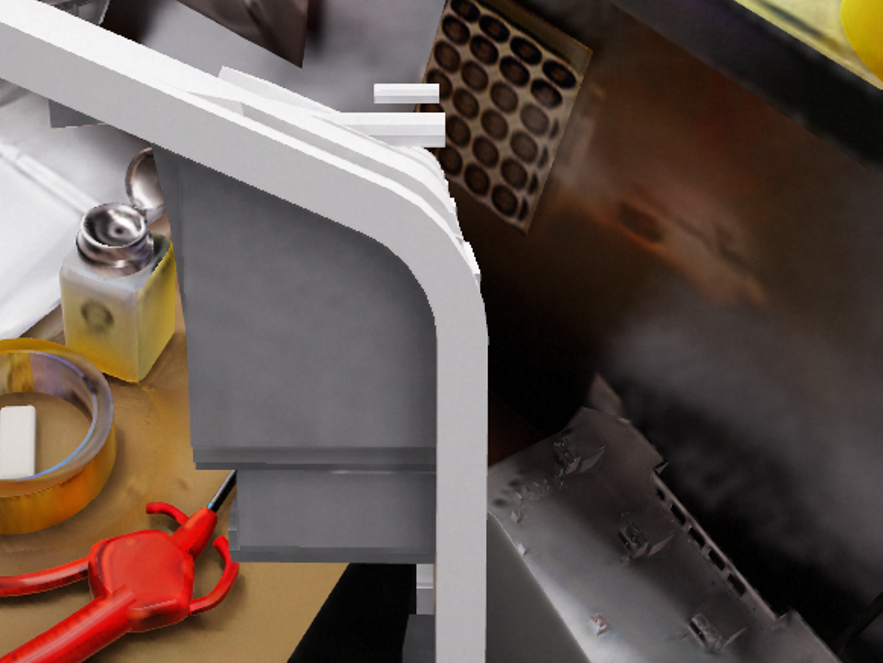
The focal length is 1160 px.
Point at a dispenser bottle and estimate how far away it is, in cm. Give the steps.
Pixel: (145, 304)
Opposite edges: (62, 306), (174, 306)
Span in the image = 174 - 62 = 112 px
True span ≈ 6.6 cm
Distance = focal length × true span / span in the image = 1160 × 6.6 / 112 = 68.4 cm
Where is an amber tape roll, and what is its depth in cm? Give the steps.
Pixel: (18, 511)
Opposite edges: (8, 339), (18, 533)
Span in the image = √((18 - 8)² + (533 - 339)²) = 194 px
True span ≈ 11.2 cm
Distance = focal length × true span / span in the image = 1160 × 11.2 / 194 = 67.0 cm
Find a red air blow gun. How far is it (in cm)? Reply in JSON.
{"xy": [146, 599], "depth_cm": 58.5}
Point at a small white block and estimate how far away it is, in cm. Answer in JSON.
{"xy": [15, 440], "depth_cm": 65.0}
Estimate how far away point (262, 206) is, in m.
0.062
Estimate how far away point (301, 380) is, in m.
0.063
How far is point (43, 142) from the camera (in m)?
0.789
